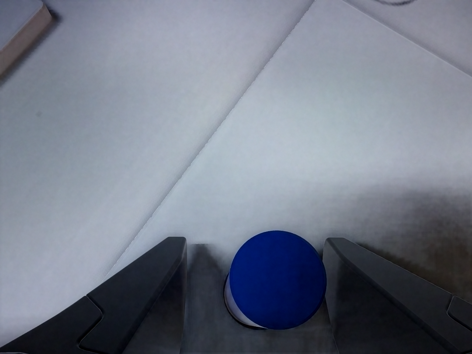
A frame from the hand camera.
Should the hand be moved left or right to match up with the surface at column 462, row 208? Right
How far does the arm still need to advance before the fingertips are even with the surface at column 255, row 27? 61 millimeters
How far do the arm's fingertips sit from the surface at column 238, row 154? 29 millimeters
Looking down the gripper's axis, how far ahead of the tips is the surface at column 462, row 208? 14 millimeters
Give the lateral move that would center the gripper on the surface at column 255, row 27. 4 millimeters to the right
